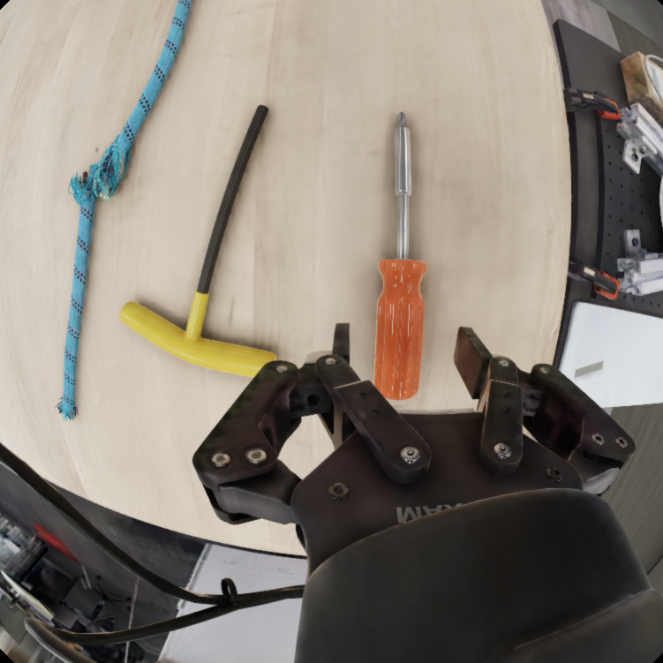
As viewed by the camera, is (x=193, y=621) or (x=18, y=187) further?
(x=18, y=187)

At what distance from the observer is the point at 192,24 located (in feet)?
0.521

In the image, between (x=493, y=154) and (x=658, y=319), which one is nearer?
(x=493, y=154)

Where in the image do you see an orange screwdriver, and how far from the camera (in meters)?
(403,357), 0.186 meters

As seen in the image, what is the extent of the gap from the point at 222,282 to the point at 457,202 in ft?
0.564

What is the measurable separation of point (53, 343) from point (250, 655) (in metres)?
1.378

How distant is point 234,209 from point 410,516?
205mm

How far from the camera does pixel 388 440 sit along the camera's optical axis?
0.078 metres

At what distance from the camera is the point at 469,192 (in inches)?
7.42

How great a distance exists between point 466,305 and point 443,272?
29mm

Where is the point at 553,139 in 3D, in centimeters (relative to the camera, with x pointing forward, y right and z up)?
(17.1, 17.0, 14.8)

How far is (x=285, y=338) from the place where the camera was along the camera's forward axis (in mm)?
221

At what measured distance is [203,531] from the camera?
28.2 centimetres

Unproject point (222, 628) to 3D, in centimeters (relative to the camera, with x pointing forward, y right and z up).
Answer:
(87.1, -46.5, -125.3)

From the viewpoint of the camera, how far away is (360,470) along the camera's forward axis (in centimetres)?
7.7

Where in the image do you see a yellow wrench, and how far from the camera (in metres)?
(160, 335), 0.206 metres

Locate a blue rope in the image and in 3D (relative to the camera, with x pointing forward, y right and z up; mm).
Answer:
(70, 355), at (225, -242, -23)

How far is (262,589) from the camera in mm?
1115

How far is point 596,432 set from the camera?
2.97 inches

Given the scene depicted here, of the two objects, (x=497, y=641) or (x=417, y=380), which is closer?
(x=497, y=641)
